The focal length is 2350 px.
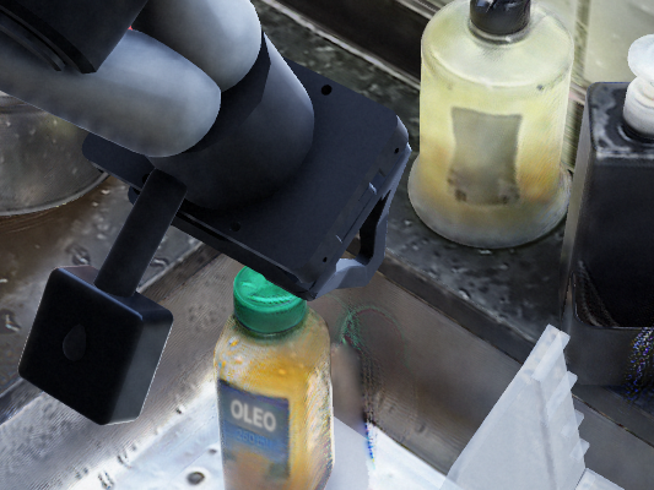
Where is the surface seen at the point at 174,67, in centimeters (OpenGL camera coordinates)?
(-4.8, 5.6, -74.5)

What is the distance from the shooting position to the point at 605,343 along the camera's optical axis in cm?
115.0

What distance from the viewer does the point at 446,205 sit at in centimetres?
123.6

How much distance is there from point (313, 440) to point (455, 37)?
0.748 feet

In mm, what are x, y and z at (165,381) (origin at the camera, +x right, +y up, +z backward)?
(-89, -75, -1288)

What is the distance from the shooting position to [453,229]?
4.062 feet

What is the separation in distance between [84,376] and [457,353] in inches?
19.42

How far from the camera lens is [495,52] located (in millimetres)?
1174

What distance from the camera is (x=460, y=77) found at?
1173mm

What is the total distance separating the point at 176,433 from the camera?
131.1 cm

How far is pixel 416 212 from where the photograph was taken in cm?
125.6

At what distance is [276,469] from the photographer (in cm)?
124.9

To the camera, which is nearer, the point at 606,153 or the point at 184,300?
the point at 606,153

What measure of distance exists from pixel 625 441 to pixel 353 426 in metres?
0.188

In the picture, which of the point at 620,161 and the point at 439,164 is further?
the point at 439,164

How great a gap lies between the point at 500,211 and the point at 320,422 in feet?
0.482

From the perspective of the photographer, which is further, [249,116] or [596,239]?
[596,239]

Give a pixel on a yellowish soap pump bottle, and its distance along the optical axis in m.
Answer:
(466, 143), 1.198 m
